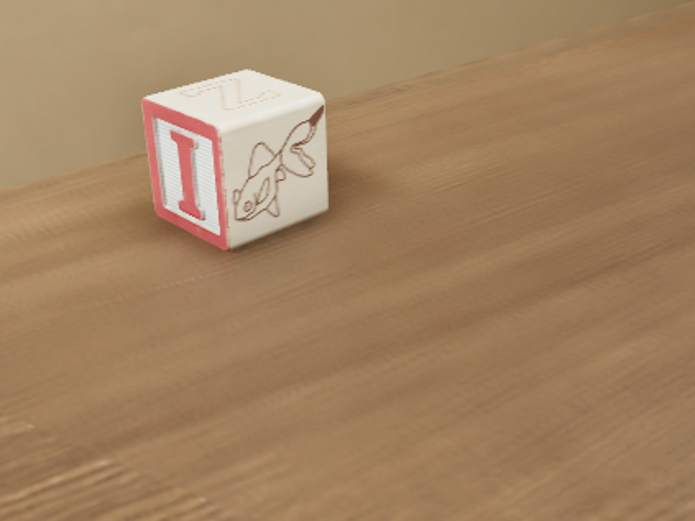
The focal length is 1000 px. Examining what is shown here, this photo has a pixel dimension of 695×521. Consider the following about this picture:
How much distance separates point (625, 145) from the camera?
276 mm

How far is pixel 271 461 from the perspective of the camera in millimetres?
157

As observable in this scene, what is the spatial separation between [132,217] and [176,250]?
0.075 ft

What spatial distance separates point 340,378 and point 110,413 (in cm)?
4.0

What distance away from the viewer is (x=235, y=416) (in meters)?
0.168

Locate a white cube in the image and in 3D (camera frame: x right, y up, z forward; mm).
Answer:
[211,145], at (-29, 25, 215)

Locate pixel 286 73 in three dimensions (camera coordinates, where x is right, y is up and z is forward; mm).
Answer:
(-18, 57, 306)

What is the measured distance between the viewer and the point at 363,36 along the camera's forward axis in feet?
1.049

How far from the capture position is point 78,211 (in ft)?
0.808

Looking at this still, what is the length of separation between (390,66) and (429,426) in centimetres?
19.0

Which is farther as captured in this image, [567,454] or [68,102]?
[68,102]

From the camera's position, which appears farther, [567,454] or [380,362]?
[380,362]

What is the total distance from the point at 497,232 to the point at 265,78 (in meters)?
0.066

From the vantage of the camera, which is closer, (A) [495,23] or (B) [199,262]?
(B) [199,262]

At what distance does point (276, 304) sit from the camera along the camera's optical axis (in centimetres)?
20.2

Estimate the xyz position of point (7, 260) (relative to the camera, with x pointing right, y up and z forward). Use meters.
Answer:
(-0.076, 0.000, 0.223)

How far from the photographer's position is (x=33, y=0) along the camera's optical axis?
0.821ft

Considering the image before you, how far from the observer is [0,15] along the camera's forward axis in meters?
0.246
